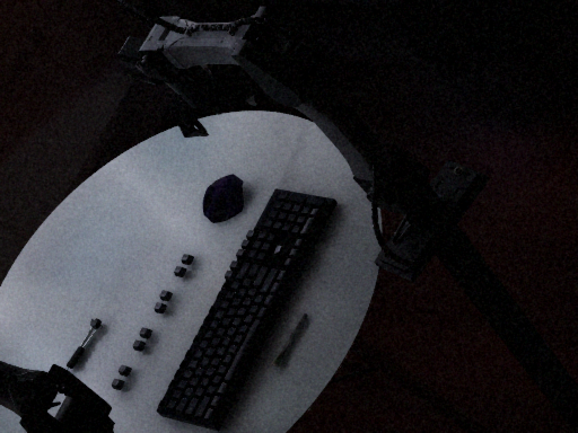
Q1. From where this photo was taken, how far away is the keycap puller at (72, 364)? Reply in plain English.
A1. I'd estimate 2.95 metres.

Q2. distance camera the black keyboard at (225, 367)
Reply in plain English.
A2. 2.75 metres from the camera.

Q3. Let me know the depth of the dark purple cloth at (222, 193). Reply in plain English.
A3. The camera is 2.99 metres from the dark purple cloth at (222, 193).

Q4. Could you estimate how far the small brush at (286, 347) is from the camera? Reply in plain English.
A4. Depth: 2.74 metres.

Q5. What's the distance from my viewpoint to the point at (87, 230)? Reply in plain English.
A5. The camera is 3.16 metres from the point at (87, 230).

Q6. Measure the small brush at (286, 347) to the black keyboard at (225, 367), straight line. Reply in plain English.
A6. About 0.10 metres, straight-line.

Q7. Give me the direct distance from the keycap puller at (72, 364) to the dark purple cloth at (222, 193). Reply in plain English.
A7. Roughly 0.39 metres.

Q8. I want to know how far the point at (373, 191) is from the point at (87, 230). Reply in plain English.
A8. I'd say 0.74 metres.

